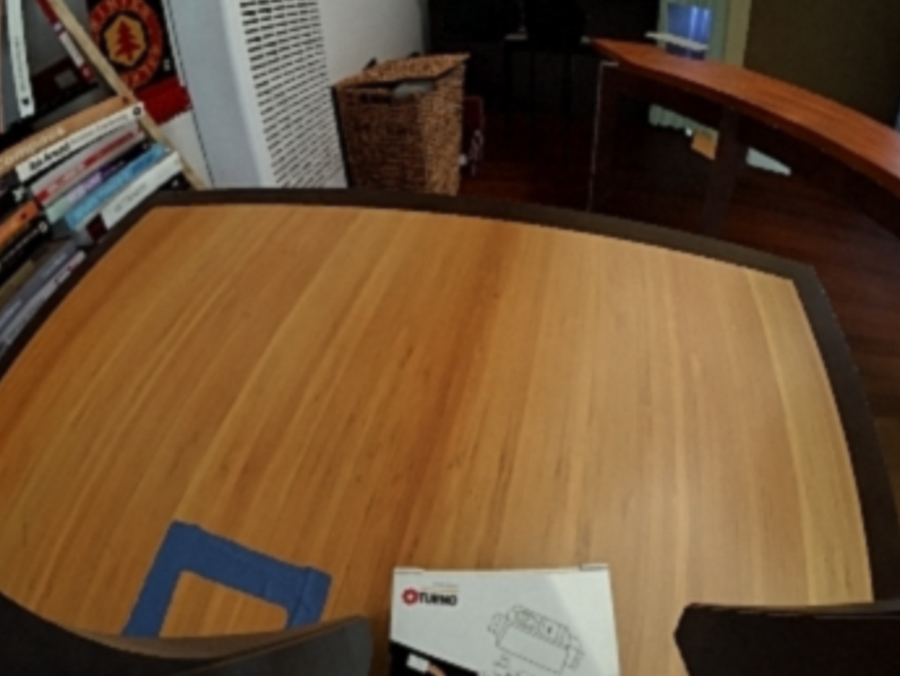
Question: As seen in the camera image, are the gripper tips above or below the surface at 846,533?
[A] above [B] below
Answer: [B]

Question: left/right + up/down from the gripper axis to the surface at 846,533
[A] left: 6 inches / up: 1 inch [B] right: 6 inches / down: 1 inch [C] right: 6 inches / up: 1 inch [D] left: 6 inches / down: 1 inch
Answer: [B]

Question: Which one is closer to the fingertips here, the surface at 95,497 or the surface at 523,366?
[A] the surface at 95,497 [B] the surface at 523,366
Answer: [B]

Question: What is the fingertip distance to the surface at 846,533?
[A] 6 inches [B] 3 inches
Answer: [A]

